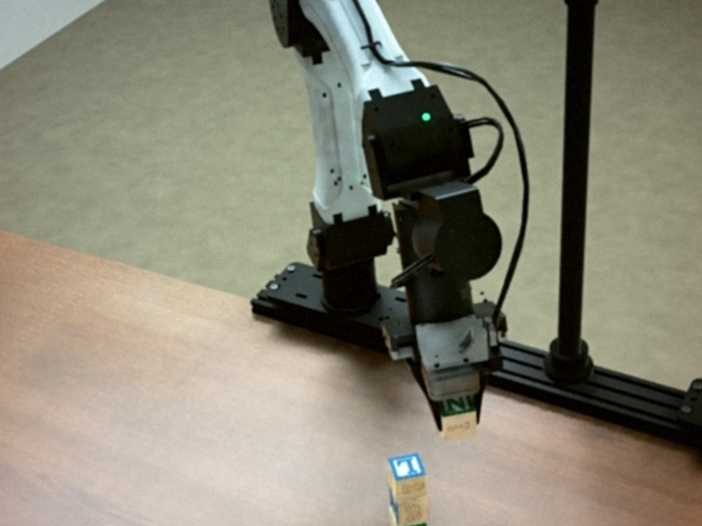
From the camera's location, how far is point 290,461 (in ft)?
4.39

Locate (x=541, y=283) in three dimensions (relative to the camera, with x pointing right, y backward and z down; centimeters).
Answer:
(41.3, -277.8, 4.5)

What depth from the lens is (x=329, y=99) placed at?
1.29m

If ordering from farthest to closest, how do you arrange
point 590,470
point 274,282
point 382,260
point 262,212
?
point 262,212 → point 382,260 → point 274,282 → point 590,470

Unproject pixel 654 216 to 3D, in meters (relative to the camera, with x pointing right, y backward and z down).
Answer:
(0.698, -2.954, -0.107)

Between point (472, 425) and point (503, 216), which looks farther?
point (503, 216)

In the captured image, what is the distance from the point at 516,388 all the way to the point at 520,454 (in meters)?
0.09

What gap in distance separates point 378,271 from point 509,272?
185.2 cm

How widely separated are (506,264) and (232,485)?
5.295 ft

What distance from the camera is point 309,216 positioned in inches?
120.38

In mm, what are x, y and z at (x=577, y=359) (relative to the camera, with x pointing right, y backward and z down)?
(241, -1361, 103)

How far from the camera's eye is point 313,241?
4.588 feet

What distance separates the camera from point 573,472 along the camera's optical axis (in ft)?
4.25

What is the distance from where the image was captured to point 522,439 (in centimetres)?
133.9

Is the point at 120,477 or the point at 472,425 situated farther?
the point at 120,477

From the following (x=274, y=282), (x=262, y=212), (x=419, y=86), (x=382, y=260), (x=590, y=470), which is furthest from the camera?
(x=262, y=212)

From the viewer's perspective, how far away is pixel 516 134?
3.269 feet

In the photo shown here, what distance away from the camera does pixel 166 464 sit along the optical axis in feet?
4.42

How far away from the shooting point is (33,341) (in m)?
1.53

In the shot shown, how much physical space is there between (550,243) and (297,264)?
56.94 inches

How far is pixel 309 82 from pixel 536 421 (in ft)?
1.40

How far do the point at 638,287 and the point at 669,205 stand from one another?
0.33 meters
